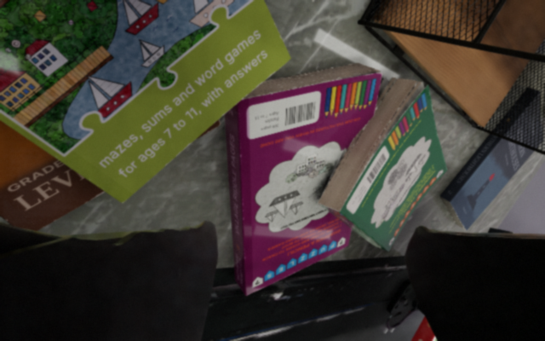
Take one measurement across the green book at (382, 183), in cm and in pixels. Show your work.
True size ≈ 14.1 cm
Edges: (356, 231), (430, 97)
Apparent size = √((430 − 356)² + (231 − 97)²) = 153 px
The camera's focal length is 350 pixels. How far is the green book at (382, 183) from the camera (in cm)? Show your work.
Depth = focal length × true size ÷ apparent size = 350 × 14.1 ÷ 153 = 32.3 cm
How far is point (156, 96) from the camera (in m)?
0.18
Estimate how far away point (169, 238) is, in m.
0.06
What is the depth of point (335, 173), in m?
0.30
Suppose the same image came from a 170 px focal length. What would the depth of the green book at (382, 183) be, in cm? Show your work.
Depth = focal length × true size ÷ apparent size = 170 × 14.1 ÷ 153 = 15.7 cm
